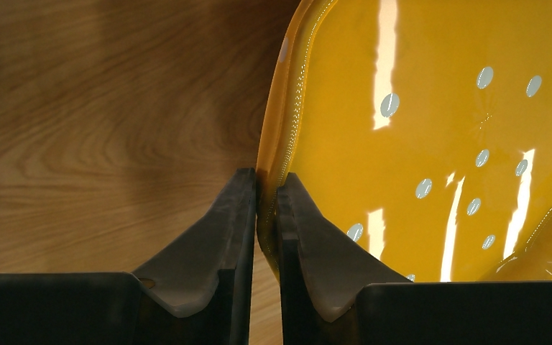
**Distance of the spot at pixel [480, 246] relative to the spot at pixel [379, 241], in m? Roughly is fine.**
About 0.06 m, straight-line.

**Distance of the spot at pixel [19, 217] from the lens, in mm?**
It's 174 mm away.

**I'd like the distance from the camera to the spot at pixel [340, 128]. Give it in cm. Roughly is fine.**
It's about 16 cm away.

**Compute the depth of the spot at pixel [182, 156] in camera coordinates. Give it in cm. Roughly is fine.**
About 19 cm.

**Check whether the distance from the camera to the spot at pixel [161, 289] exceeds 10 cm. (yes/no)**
no

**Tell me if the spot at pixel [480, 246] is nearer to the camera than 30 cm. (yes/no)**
yes

